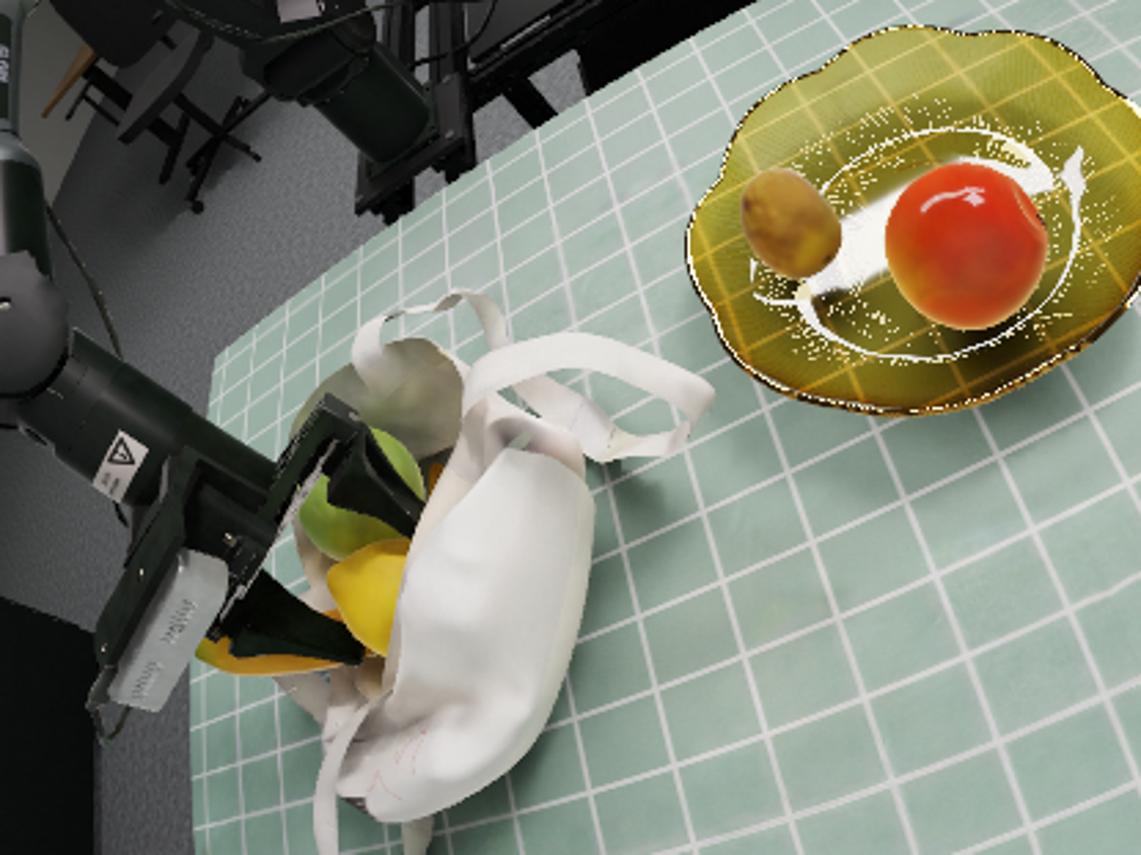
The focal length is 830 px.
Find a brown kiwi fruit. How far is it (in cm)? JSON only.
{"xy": [806, 224], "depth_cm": 39.9}
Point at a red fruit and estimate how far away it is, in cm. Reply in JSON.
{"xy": [955, 229], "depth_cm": 32.4}
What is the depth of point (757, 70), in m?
0.542
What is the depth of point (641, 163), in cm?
55.2
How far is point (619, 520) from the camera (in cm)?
43.3
